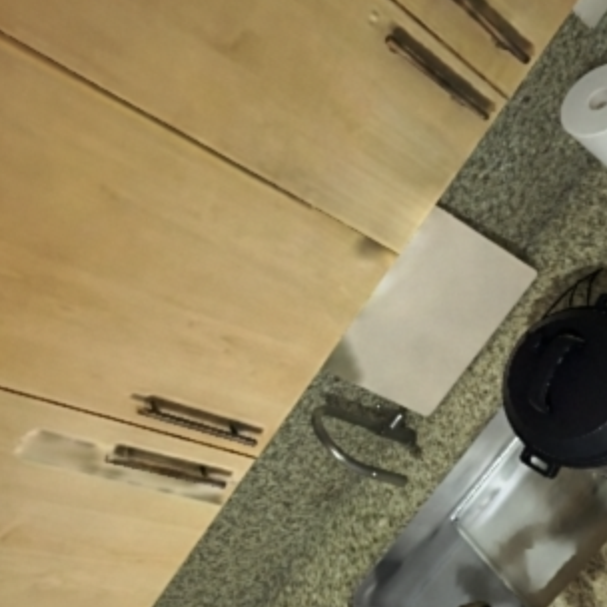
What depth would a depth sensor at the camera report for the point at x=276, y=506? Tell me briefly.

65.0 inches from the camera.

What depth would a depth sensor at the camera report for the point at x=132, y=606? Tell me briefly.

45.2 inches from the camera.

What depth would a depth sensor at the camera report for the point at x=100, y=298? Tell me briefly.

32.5 inches from the camera.

What depth would a depth sensor at the camera report for the point at x=498, y=2? Tell me briefly.

33.2 inches from the camera.

What depth would a depth sensor at the camera report for the point at x=606, y=38? Tell me briefly.

52.4 inches from the camera.

